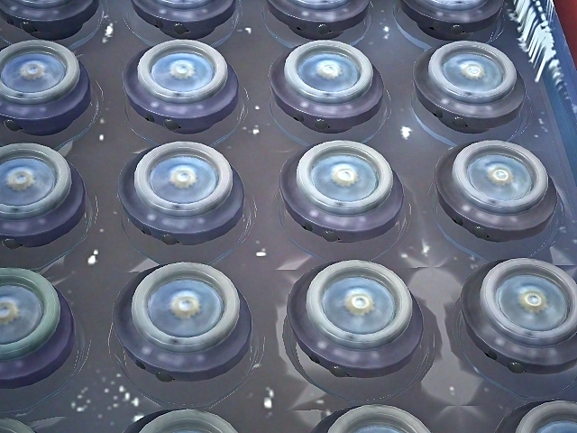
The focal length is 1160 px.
### Going by depth from the camera, is point [147, 363] the nearer one relative to point [196, 163]? Yes or no?
yes

### I want to know how far point [429, 89] is from point [205, 337].
12.7 cm

### point [429, 89] vs point [23, 315], which is further away
point [429, 89]

### Quick one: point [205, 337] or point [517, 165], which is farther out from the camera?
point [517, 165]

### Camera distance of point [532, 196]?
35.3 cm

